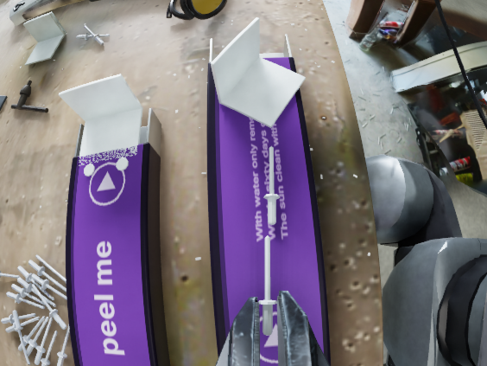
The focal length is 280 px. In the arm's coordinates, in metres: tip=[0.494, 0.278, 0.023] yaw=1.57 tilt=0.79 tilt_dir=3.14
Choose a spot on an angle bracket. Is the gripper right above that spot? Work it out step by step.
Angle bracket: at (237, 68)
Spot straight below the gripper: (266, 294)
Offset right in the picture ≈ -0.015 m
Offset up in the picture ≈ 0.118 m
Picture right, in the arm's axes = (cos(yaw), sin(yaw)) = (cos(1.57), sin(1.57)) = (0.001, 1.000)
Picture up, in the arm's axes = (-sin(yaw), cos(yaw)) = (-1.000, 0.001)
Move = offset right × picture right + offset up × picture up = -0.015 × (0.001, 1.000) + 0.118 × (-1.000, 0.001) = (-0.118, -0.015) m
New position = tip + move = (0.494, 0.278) + (-0.118, -0.015) = (0.376, 0.263) m
Distance to move = √((-0.118)² + (-0.015)²) = 0.119 m
Lined up (within 0.02 m)? 0.119 ≥ 0.02, so no
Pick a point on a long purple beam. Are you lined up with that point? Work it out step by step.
Long purple beam: at (122, 215)
Spot straight below the gripper: (266, 294)
Offset right in the picture ≈ -0.076 m
Offset up in the picture ≈ 0.038 m
Picture right, in the arm's axes = (cos(yaw), sin(yaw)) = (cos(1.57), sin(1.57)) = (0.001, 1.000)
Picture up, in the arm's axes = (-sin(yaw), cos(yaw)) = (-1.000, 0.001)
Move = offset right × picture right + offset up × picture up = -0.076 × (0.001, 1.000) + 0.038 × (-1.000, 0.001) = (-0.038, -0.076) m
New position = tip + move = (0.494, 0.278) + (-0.038, -0.076) = (0.456, 0.202) m
Distance to move = √((-0.038)² + (-0.076)²) = 0.085 m
Lined up (within 0.02 m)? 0.085 ≥ 0.02, so no
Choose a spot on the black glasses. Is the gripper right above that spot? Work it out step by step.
Black glasses: at (195, 3)
Spot straight below the gripper: (266, 294)
Offset right in the picture ≈ -0.055 m
Offset up in the picture ≈ 0.217 m
Picture right, in the arm's axes = (cos(yaw), sin(yaw)) = (cos(1.57), sin(1.57)) = (0.001, 1.000)
Picture up, in the arm's axes = (-sin(yaw), cos(yaw)) = (-1.000, 0.001)
Move = offset right × picture right + offset up × picture up = -0.055 × (0.001, 1.000) + 0.217 × (-1.000, 0.001) = (-0.217, -0.055) m
New position = tip + move = (0.494, 0.278) + (-0.217, -0.055) = (0.277, 0.223) m
Distance to move = √((-0.217)² + (-0.055)²) = 0.224 m
Lined up (within 0.02 m)? 0.224 ≥ 0.02, so no
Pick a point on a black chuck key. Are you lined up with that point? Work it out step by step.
Black chuck key: at (27, 93)
Spot straight below the gripper: (266, 294)
Offset right in the picture ≈ -0.216 m
Offset up in the picture ≈ 0.157 m
Picture right, in the arm's axes = (cos(yaw), sin(yaw)) = (cos(1.57), sin(1.57)) = (0.001, 1.000)
Picture up, in the arm's axes = (-sin(yaw), cos(yaw)) = (-1.000, 0.001)
Move = offset right × picture right + offset up × picture up = -0.216 × (0.001, 1.000) + 0.157 × (-1.000, 0.001) = (-0.157, -0.216) m
New position = tip + move = (0.494, 0.278) + (-0.157, -0.216) = (0.337, 0.062) m
Distance to move = √((-0.157)² + (-0.216)²) = 0.267 m
Lined up (within 0.02 m)? 0.267 ≥ 0.02, so no
